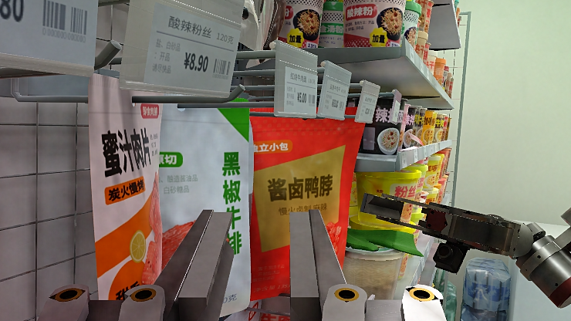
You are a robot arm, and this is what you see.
Query: The green curved sheet @ [406, 244] is how far from the camera (meters)? Digits only.
Result: 0.789
Query: The spot at pixel [244, 213] is how far from the camera (meters)? Digits only.
Result: 0.491
Query: The spot at pixel [167, 59] is how far from the camera (meters)? Digits only.
Result: 0.164
Query: The spot at pixel [16, 261] is how far from the camera (meters)? Digits only.
Result: 0.467
